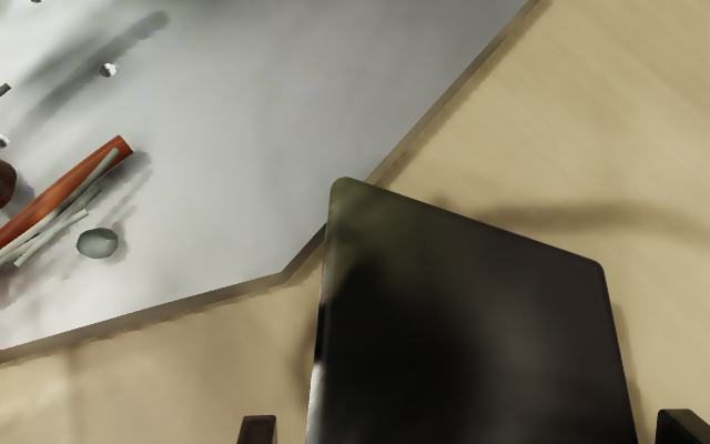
### How far is the spot at (230, 37) from the spot at (505, 131)?
A: 9.8 cm B: 1.4 cm C: 2.6 cm D: 5.1 cm
A: 9.8 cm

### Say the depth of the spot at (28, 103).
A: 10.5 cm B: 21.5 cm
B: 21.5 cm

### How far from the camera would you say the spot at (316, 177) is?
A: 33.3 cm B: 20.7 cm
B: 20.7 cm

### Please report the distance between the lens and the spot at (230, 37).
A: 46.0 cm B: 22.6 cm C: 65.8 cm D: 32.2 cm
B: 22.6 cm

### Depth reading at the spot at (111, 52)?
A: 22.3 cm B: 44.9 cm
A: 22.3 cm

